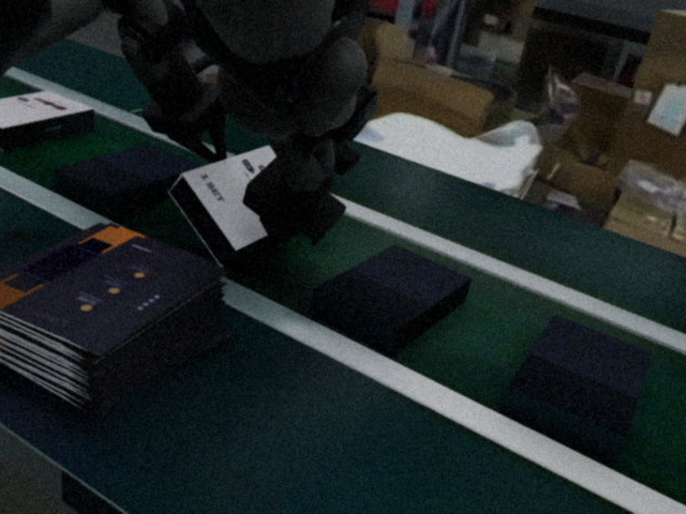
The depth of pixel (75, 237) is 68.5 centimetres.
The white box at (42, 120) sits 107.9 centimetres from the camera.
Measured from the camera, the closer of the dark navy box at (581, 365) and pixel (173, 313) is pixel (173, 313).
